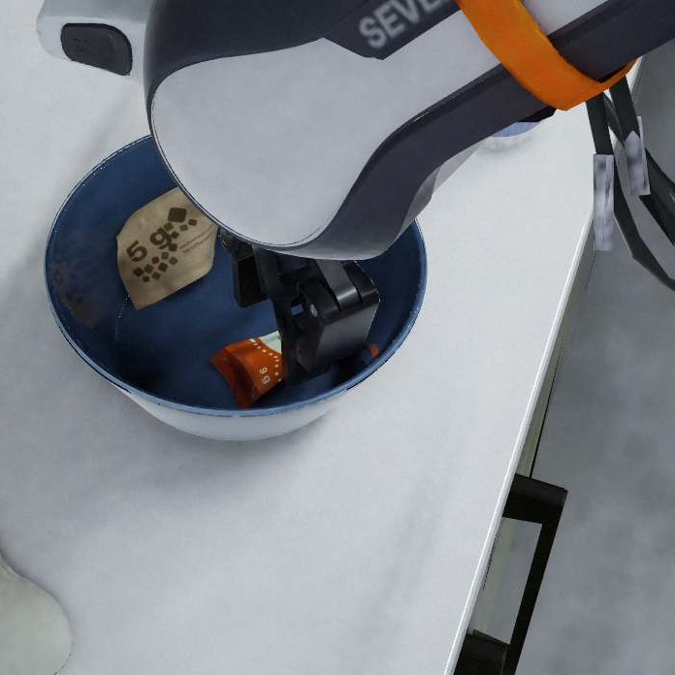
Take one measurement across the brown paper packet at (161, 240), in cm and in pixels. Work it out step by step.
Real size ≈ 4.4 cm
Edges: (142, 206), (186, 284)
Size in pixels = √((186 - 142)² + (284 - 206)²) = 90 px
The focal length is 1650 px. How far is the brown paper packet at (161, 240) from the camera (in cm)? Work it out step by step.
Distance from the camera = focal length · real size / size in pixels = 1650 · 4.4 / 90 = 80.7 cm
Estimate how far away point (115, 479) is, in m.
0.767
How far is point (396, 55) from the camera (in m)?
0.419
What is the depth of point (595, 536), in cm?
174.6
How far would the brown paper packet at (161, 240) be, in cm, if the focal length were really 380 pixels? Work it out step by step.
Distance from the camera = focal length · real size / size in pixels = 380 · 4.4 / 90 = 18.6 cm
